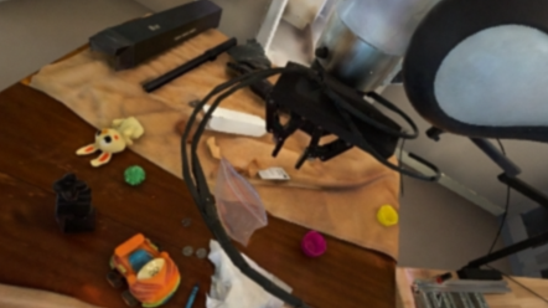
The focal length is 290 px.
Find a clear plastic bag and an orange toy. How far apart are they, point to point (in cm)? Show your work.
Clear plastic bag: pixel (242, 209), depth ≈ 54.6 cm
Orange toy: pixel (138, 252), depth ≈ 49.1 cm
Offset in the image plane ≈ 18.3 cm
Depth offset = 54.6 − 49.1 = 5.5 cm
Distance = √(offset in the image plane² + depth offset²) = √(18.3² + 5.5²) = 19.1 cm
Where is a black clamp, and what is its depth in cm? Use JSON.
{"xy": [71, 189], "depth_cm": 43.7}
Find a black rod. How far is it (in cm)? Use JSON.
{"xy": [169, 77], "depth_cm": 79.8}
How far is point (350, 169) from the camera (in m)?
0.889
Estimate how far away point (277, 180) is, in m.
0.768
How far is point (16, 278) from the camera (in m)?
0.451
